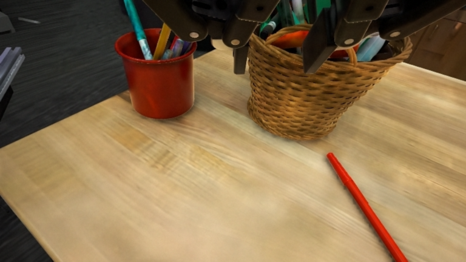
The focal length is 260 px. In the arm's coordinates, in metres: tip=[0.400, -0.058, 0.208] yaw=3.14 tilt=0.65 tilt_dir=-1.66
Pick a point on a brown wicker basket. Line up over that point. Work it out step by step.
Brown wicker basket: pixel (273, 79)
Spot straight below the gripper: (248, 184)
Offset right in the image: about 0.021 m
Offset up in the image: about 0.066 m
Image right, in the arm's axes = (cos(yaw), sin(yaw)) = (cos(3.14), sin(3.14)) = (-1.000, 0.002)
Image up, in the arm's axes = (-sin(yaw), cos(yaw)) = (-0.002, -1.000)
Move = offset right * image right + offset up * image up = 0.021 * (-1.000, 0.002) + 0.066 * (-0.002, -1.000) = (-0.021, -0.066) m
New position = tip + move = (0.400, -0.058) + (-0.021, -0.066) = (0.379, -0.124) m
Length of the move = sqrt((-0.021)^2 + (-0.066)^2) = 0.069 m
Already lined up (within 0.02 m)? 0.069 >= 0.02, so no
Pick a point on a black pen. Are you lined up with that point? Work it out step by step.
Black pen: pixel (276, 20)
Spot straight below the gripper: (248, 184)
Offset right in the image: about 0.026 m
Offset up in the image: about 0.121 m
Image right, in the arm's axes = (cos(yaw), sin(yaw)) = (cos(3.14), sin(3.14)) = (-1.000, 0.002)
Image up, in the arm's axes = (-sin(yaw), cos(yaw)) = (-0.002, -1.000)
Move = offset right * image right + offset up * image up = 0.026 * (-1.000, 0.002) + 0.121 * (-0.002, -1.000) = (-0.026, -0.121) m
New position = tip + move = (0.400, -0.058) + (-0.026, -0.121) = (0.374, -0.179) m
Length of the move = sqrt((-0.026)^2 + (-0.121)^2) = 0.124 m
Lined up (within 0.02 m)? 0.124 >= 0.02, so no
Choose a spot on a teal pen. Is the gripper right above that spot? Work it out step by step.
Teal pen: pixel (130, 3)
Spot straight below the gripper: (248, 184)
Offset right in the image: about -0.136 m
Offset up in the image: about 0.173 m
Image right, in the arm's axes = (cos(yaw), sin(yaw)) = (cos(3.14), sin(3.14)) = (-1.000, 0.002)
Image up, in the arm's axes = (-sin(yaw), cos(yaw)) = (-0.002, -1.000)
Move = offset right * image right + offset up * image up = -0.136 * (-1.000, 0.002) + 0.173 * (-0.002, -1.000) = (0.136, -0.173) m
New position = tip + move = (0.400, -0.058) + (0.136, -0.173) = (0.536, -0.231) m
Length of the move = sqrt(0.136^2 + (-0.173)^2) = 0.220 m
Lined up (within 0.02 m)? 0.220 >= 0.02, so no
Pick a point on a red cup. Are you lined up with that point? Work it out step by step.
Red cup: pixel (173, 85)
Spot straight below the gripper: (248, 184)
Offset right in the image: about -0.082 m
Offset up in the image: about 0.098 m
Image right, in the arm's axes = (cos(yaw), sin(yaw)) = (cos(3.14), sin(3.14)) = (-1.000, 0.002)
Image up, in the arm's axes = (-sin(yaw), cos(yaw)) = (-0.002, -1.000)
Move = offset right * image right + offset up * image up = -0.082 * (-1.000, 0.002) + 0.098 * (-0.002, -1.000) = (0.082, -0.098) m
New position = tip + move = (0.400, -0.058) + (0.082, -0.098) = (0.482, -0.156) m
Length of the move = sqrt(0.082^2 + (-0.098)^2) = 0.128 m
Lined up (within 0.02 m)? 0.128 >= 0.02, so no
